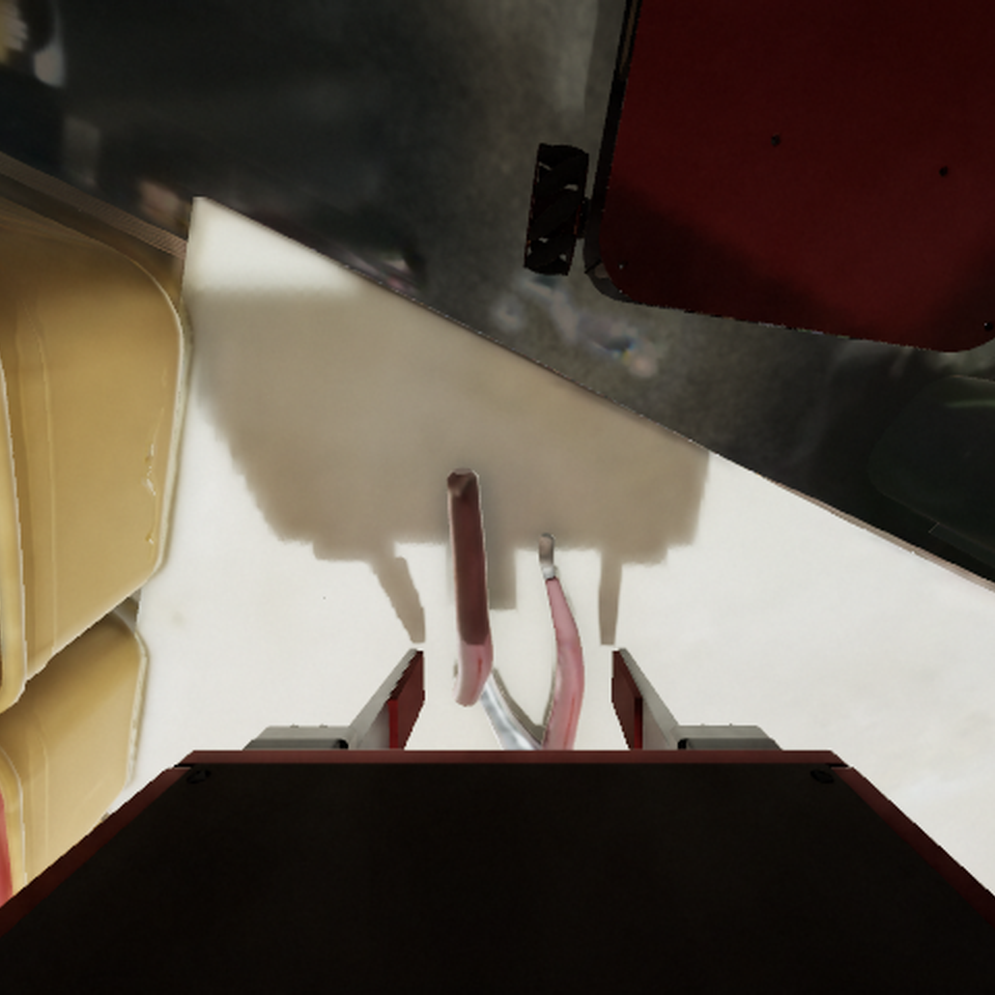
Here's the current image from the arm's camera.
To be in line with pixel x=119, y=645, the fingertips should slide 7 inches to the left.
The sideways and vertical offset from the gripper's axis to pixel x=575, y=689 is 1 inch to the right and 0 inches down.
